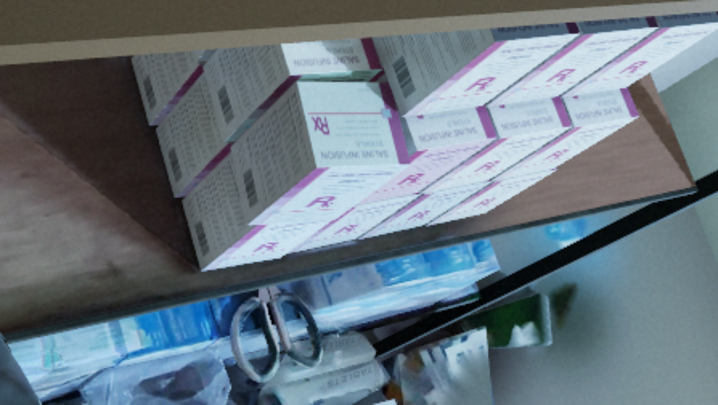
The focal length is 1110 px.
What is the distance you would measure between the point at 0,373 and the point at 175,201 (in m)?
0.449

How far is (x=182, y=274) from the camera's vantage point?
2.924 feet

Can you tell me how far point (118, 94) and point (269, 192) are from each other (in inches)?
8.58

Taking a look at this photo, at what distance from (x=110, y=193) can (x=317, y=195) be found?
0.203 metres

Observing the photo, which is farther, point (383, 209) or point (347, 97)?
point (383, 209)

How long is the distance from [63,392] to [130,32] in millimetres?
936

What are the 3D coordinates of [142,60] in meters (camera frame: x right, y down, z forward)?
(-0.179, -0.118, 0.920)

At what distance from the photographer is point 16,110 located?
87.2 centimetres

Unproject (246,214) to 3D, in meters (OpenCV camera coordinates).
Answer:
(-0.082, 0.009, 0.804)

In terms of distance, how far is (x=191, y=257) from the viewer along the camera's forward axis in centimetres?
90.0

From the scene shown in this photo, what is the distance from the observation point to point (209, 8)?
0.395 meters

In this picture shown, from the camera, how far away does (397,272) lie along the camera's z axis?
1316 mm

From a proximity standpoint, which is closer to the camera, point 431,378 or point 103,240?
point 103,240

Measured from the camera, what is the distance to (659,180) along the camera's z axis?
1.215m

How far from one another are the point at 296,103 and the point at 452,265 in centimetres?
66.1

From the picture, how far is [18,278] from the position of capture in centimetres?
82.4

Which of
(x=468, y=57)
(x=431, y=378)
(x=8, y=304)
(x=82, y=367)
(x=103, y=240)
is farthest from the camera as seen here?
(x=431, y=378)

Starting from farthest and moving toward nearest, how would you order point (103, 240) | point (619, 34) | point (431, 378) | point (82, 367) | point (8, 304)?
point (431, 378)
point (82, 367)
point (103, 240)
point (8, 304)
point (619, 34)

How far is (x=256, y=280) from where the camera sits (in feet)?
3.026

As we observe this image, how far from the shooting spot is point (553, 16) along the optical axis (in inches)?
19.52

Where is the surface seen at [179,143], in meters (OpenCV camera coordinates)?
(-0.144, -0.047, 0.891)

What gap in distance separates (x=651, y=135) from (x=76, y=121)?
2.137 ft

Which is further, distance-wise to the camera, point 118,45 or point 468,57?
point 468,57
